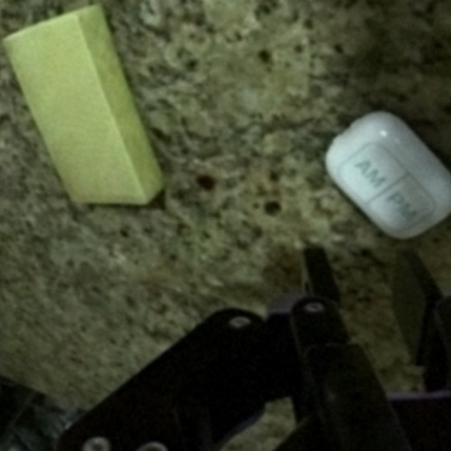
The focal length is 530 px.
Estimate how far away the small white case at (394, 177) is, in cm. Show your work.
Physical size: about 5.8 cm
Edges: (347, 130), (438, 221)
Size in the image = sqrt((438 - 347)^2 + (221 - 130)^2) = 129 px
Distance = focal length * physical size / size in the image = 530 * 5.8 / 129 = 23.8 cm
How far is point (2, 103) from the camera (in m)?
0.326
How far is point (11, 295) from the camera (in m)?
0.506
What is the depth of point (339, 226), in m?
0.280
